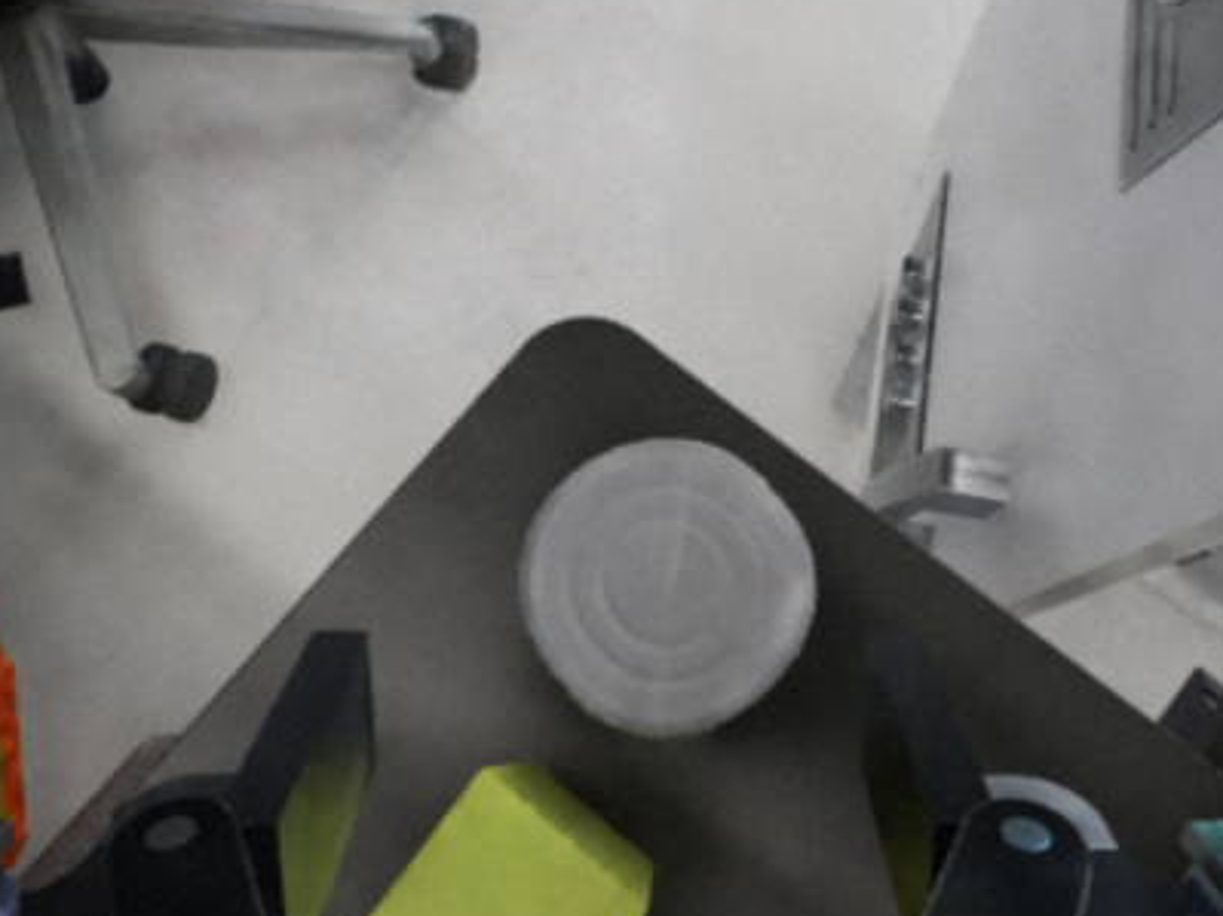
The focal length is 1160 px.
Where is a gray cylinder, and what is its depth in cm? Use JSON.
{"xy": [681, 611], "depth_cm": 17.2}
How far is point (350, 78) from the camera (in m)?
1.11
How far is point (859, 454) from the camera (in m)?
0.97
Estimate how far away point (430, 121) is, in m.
1.09
